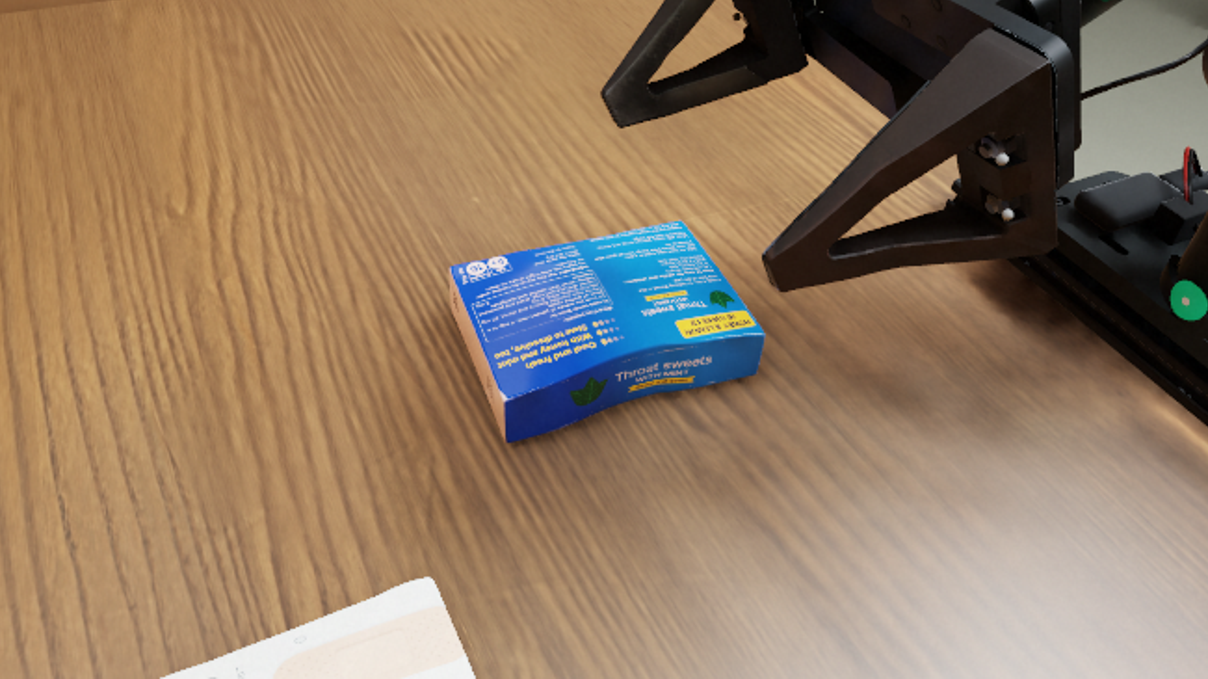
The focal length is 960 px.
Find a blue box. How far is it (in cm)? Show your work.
Pixel: (629, 315)
Edges: (472, 357), (730, 284)
Span in the image = sqrt((730 - 472)^2 + (357 - 284)^2) = 268 px
True span: about 11.3 cm
Distance from the camera = focal length * true span / span in the image = 960 * 11.3 / 268 = 40.5 cm
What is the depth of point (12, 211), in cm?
45.4
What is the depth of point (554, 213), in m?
0.489
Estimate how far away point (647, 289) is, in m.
0.400
